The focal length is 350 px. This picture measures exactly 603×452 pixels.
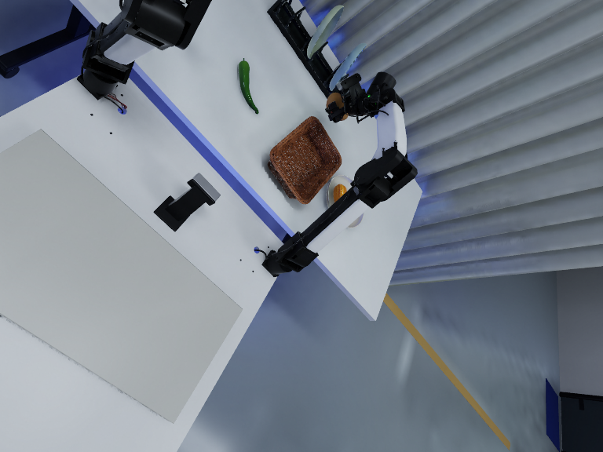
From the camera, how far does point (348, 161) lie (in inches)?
52.05

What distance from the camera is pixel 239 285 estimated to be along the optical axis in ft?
2.940

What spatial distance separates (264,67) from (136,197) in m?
0.623

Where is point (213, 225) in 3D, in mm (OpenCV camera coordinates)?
(-226, -1, 882)

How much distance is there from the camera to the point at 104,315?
644 mm

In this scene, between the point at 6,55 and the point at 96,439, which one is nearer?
the point at 96,439

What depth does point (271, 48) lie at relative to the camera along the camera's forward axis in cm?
115.6

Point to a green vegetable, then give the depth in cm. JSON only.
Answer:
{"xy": [246, 92], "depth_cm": 101.0}

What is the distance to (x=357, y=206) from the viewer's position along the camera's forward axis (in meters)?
0.813

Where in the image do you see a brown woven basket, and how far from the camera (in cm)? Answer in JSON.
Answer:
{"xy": [306, 132], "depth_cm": 115.7}

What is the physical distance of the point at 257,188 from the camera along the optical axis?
991mm

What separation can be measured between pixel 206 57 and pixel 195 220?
18.52 inches

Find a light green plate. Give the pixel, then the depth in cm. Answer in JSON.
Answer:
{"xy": [315, 41], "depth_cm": 113.4}

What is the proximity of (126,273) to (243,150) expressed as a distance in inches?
18.47

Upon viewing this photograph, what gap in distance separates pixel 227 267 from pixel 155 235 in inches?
8.12

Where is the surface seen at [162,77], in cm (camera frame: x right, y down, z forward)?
(-34.6, -36.9, 85.7)

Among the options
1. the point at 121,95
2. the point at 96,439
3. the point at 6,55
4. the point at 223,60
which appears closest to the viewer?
the point at 96,439

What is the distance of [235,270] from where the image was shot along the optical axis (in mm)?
898

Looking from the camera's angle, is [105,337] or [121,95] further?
[121,95]

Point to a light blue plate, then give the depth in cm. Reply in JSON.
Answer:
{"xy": [353, 52], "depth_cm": 116.2}

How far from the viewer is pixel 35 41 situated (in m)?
1.272
